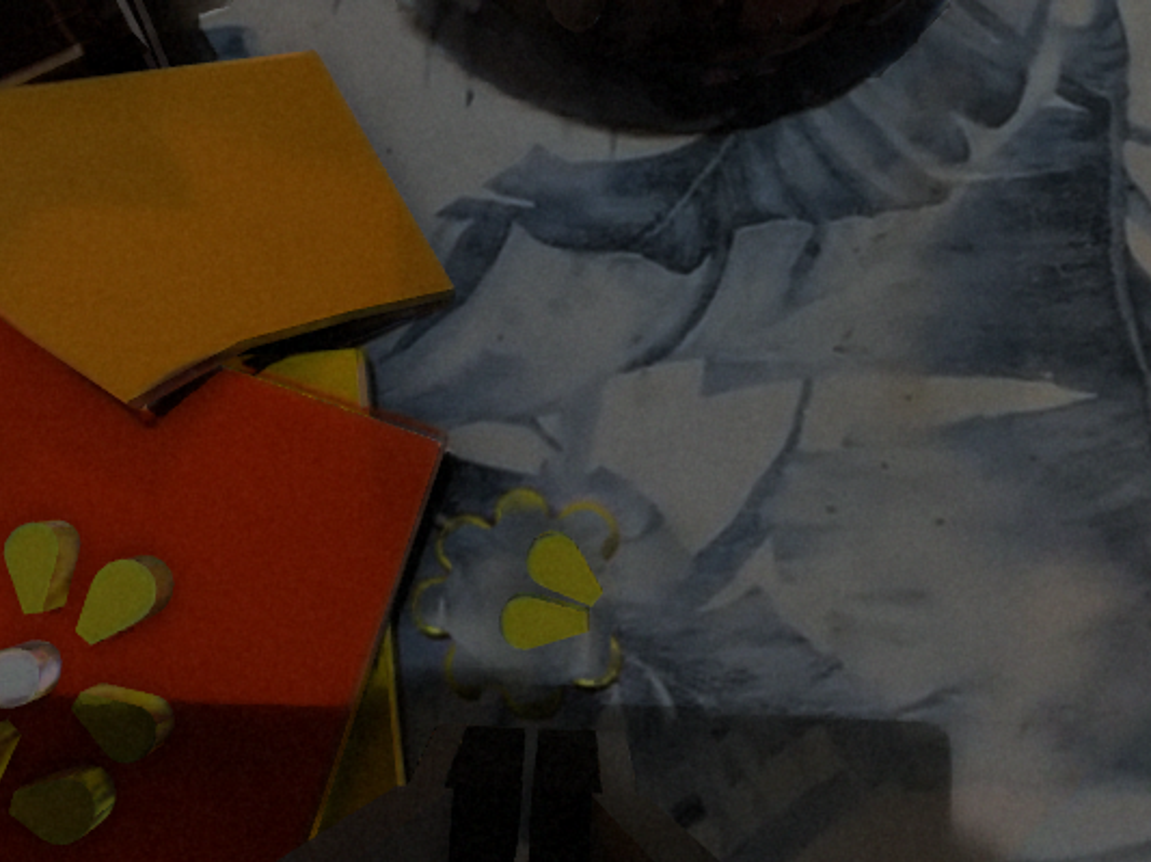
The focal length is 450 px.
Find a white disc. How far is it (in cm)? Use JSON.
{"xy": [9, 681], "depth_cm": 9.0}
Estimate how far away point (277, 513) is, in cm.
9.7
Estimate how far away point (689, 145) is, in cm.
11.9
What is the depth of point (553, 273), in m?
0.116
